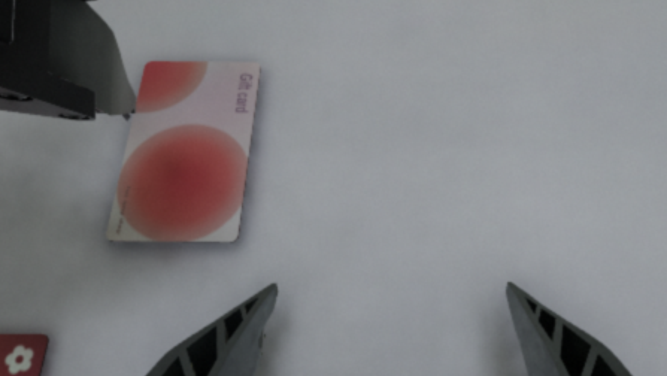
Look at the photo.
<question>Find the distance between the spot at (109, 327) and the camera.</question>
<answer>~192 mm</answer>
<question>How far away from the viewer does the spot at (42, 57) sit?</question>
<answer>~104 mm</answer>
<question>Work out how far the spot at (284, 255) is from the camera's viewpoint.</question>
<answer>~191 mm</answer>
